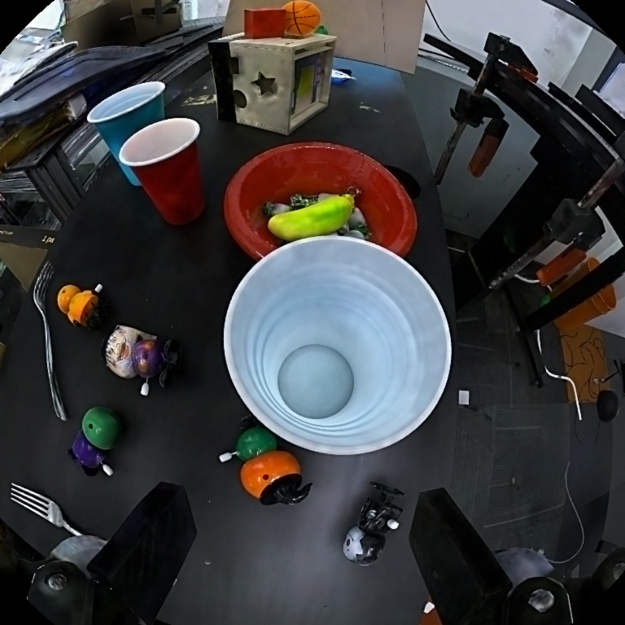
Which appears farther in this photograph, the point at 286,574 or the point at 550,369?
the point at 550,369

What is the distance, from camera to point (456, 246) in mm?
1292

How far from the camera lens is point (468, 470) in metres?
0.84

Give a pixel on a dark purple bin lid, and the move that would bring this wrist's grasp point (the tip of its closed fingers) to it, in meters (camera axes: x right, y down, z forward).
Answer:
(125, 59), offset (-0.359, -0.548, 0.225)

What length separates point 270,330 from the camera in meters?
0.16

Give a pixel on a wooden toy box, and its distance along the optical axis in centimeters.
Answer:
(300, 89), 32.5 centimeters

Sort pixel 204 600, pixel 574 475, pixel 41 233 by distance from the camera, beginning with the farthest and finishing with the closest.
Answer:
pixel 574 475 → pixel 41 233 → pixel 204 600

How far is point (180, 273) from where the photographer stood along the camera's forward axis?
245mm

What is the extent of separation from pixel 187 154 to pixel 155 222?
0.11 meters

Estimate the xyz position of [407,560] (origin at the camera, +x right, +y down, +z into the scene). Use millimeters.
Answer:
(79, 206, 158)

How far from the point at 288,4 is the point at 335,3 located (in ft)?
1.32

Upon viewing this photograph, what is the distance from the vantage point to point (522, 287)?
1.24m

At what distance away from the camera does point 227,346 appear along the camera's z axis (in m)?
0.10

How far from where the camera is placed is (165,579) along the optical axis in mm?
37

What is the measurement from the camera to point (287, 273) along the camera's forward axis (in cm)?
13.6

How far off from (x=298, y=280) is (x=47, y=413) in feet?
0.91

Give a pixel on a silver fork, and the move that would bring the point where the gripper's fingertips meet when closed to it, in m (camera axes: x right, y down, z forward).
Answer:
[50, 369], offset (-0.244, -0.001, 0.112)

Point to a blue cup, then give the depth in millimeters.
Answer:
(292, 329), 189 millimeters

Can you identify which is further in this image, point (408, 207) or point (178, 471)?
point (408, 207)

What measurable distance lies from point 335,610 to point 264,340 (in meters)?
0.23

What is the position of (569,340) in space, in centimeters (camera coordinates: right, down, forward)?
(150.3, 16.4, 114.0)
